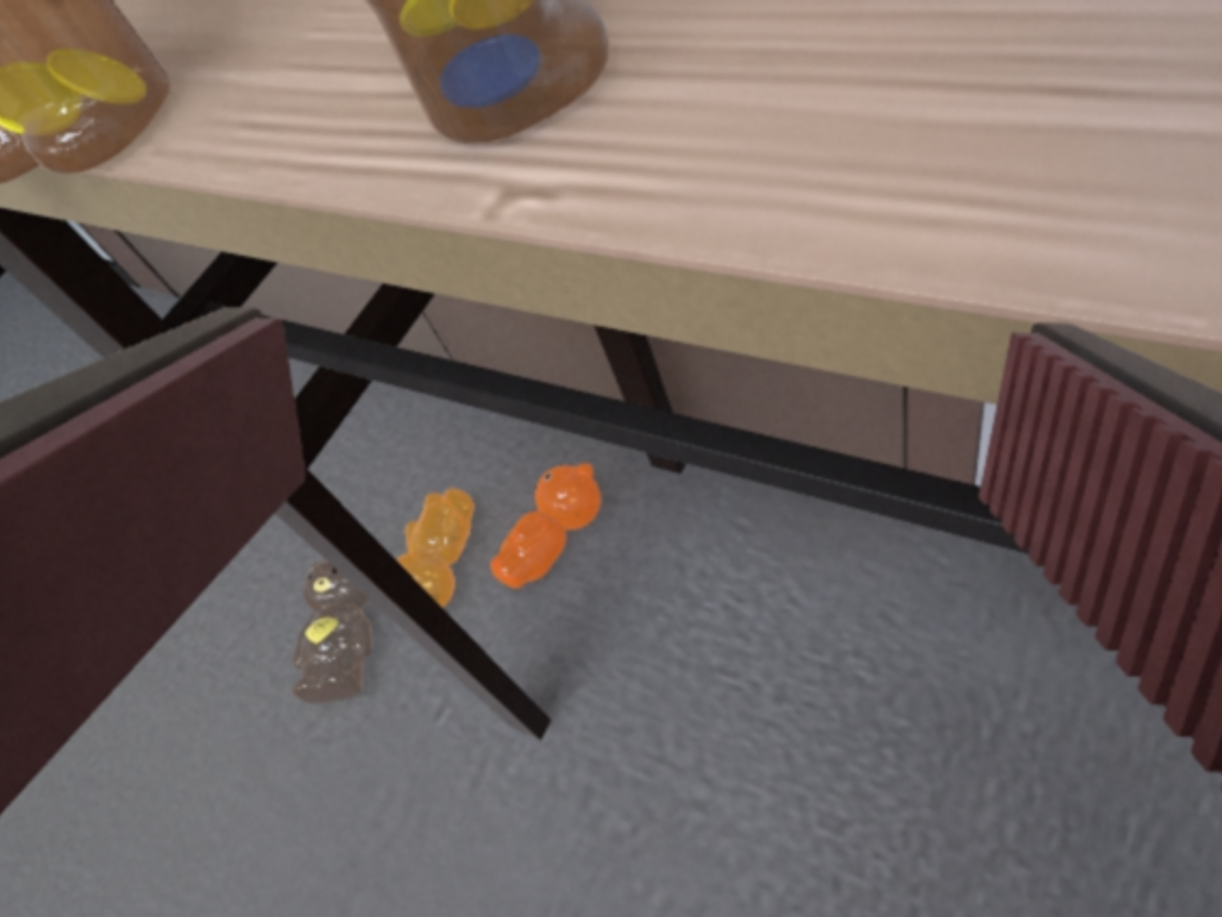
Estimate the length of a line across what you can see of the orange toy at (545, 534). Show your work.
Actual size ≈ 16.6 cm
Endpoints: (514, 588), (587, 463)
Size in the image = √((587 − 514)² + (588 − 463)²) = 145 px
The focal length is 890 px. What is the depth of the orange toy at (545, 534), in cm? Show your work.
Depth = focal length × actual size ÷ size in the image = 890 × 16.6 ÷ 145 = 101.9 cm
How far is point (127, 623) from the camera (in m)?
0.076
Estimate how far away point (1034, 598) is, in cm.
88.8
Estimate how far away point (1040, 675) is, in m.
0.847
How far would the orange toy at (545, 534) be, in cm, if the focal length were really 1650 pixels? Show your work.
Depth = focal length × actual size ÷ size in the image = 1650 × 16.6 ÷ 145 = 188.9 cm
